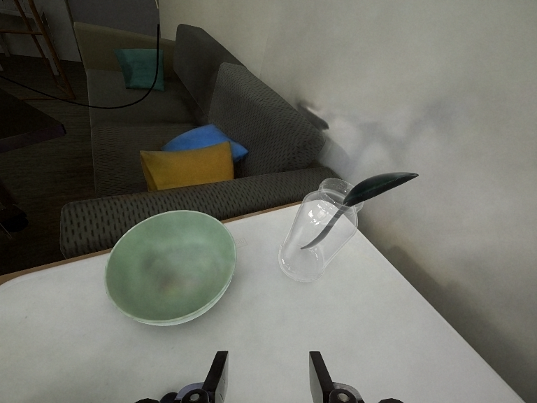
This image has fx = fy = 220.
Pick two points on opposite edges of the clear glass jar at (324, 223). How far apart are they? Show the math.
True span ≈ 17.4 cm
Opposite edges: (297, 280), (346, 181)
Apparent span = √((346 - 297)² + (280 - 181)²) = 110 px
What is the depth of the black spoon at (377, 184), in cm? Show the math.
True span ≈ 6.7 cm
Opposite edges: (343, 200), (404, 172)
Apparent span = √((404 - 343)² + (200 - 172)²) = 67 px
Distance = focal length × true span / apparent span = 220 × 6.7 / 67 = 22.0 cm
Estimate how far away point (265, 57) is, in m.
1.02
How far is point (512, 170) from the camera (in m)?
0.43
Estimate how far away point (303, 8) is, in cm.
78.2
